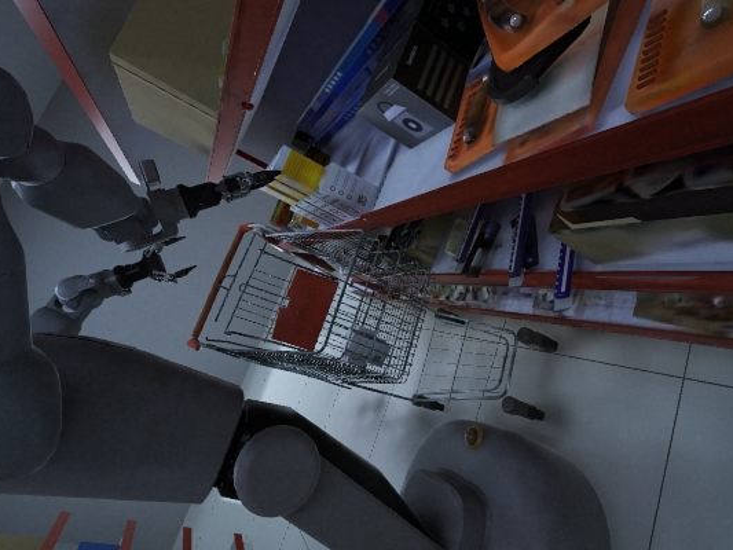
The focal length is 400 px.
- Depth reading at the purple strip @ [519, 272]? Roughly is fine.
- 81 cm.
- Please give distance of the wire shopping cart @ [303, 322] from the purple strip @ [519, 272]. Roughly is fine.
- 78 cm.
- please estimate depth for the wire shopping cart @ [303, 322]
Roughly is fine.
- 136 cm.
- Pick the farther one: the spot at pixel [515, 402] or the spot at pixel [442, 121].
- The spot at pixel [515, 402].
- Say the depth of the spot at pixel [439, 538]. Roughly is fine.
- 87 cm.
